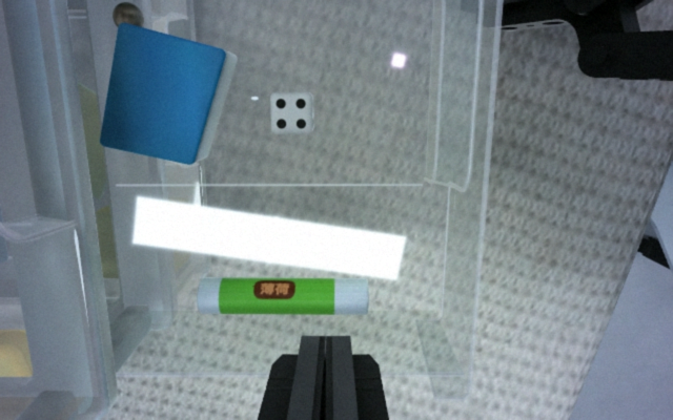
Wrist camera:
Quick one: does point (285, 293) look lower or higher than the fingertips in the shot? Point (285, 293) is higher in the shot.
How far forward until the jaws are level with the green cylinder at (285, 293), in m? 0.068 meters more.
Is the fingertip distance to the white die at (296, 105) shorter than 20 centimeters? Yes
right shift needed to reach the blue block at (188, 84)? No
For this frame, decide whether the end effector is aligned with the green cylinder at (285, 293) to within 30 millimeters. Yes
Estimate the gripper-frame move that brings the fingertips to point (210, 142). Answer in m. Go 0.048 meters left, 0.056 meters up and 0.079 meters forward.
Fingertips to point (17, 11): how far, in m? 0.128 meters from the fingertips.
